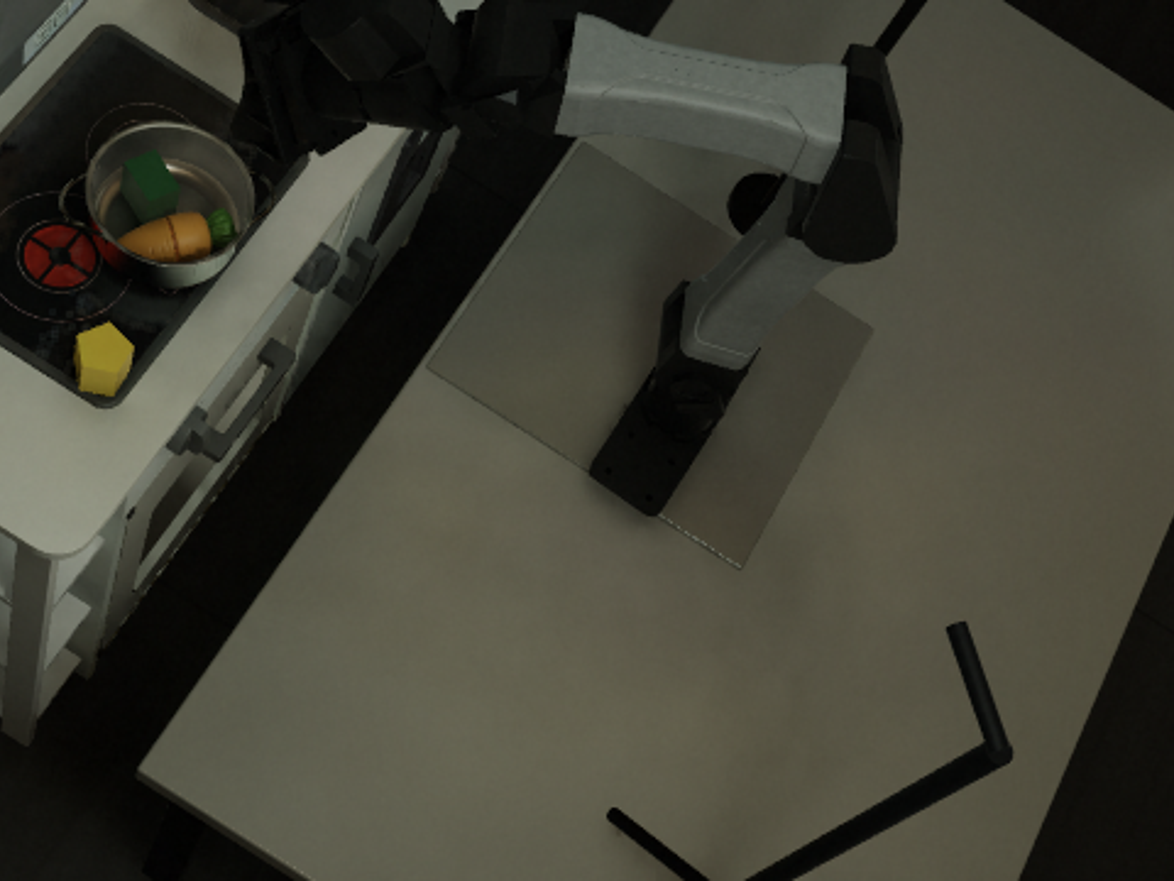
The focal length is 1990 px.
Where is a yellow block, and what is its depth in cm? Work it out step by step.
Position in the image: (103, 346)
Opposite edges: (95, 393), (109, 323)
Apparent span = √((109 - 95)² + (393 - 323)²) = 71 px
Physical span ≈ 5.3 cm
Depth = focal length × physical span / apparent span = 1990 × 5.3 / 71 = 148.5 cm
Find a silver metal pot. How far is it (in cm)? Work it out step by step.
Position in the image: (191, 155)
Opposite edges: (105, 144), (229, 259)
Apparent span = √((229 - 105)² + (259 - 144)²) = 169 px
Physical span ≈ 12.2 cm
Depth = focal length × physical span / apparent span = 1990 × 12.2 / 169 = 143.7 cm
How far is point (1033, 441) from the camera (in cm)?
178.5
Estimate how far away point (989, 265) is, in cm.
185.2
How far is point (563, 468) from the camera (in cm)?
164.9
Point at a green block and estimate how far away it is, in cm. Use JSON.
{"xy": [147, 177], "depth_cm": 146.3}
